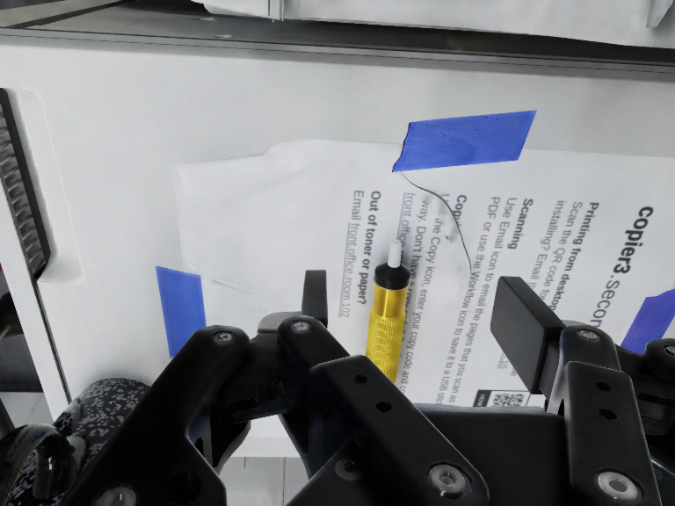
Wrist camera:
- Is the spot at pixel 131,394 located more distant from the camera compared to the spot at pixel 453,156?
A. Yes B. No
- A.
- Tell me how far into the scene the spot at pixel 123,164 sits, measured from the camera.
A. 4.7 in B. 2.4 in C. 9.1 in D. 1.2 in
- C.
- The yellow desoldering pump at pixel 391,273 closer than 4.2 in to the lens?
A. Yes B. No
- B.
- Tell me how far into the scene the spot at pixel 30,199 sits, measured from the camera.
A. 14.5 in B. 7.1 in C. 10.2 in
- C.
- Measure the yellow desoldering pump at pixel 391,273 to the spot at pixel 453,156, straight line.
A. 2.6 in B. 11.7 in C. 7.1 in D. 4.3 in
- A.
- For this photo, is the spot at pixel 517,312 or the spot at pixel 20,160 closer to the camera?
A. the spot at pixel 517,312 B. the spot at pixel 20,160
- A.
- What's the camera's distance to the spot at pixel 473,227?
A. 6.3 in B. 10.2 in
- B.
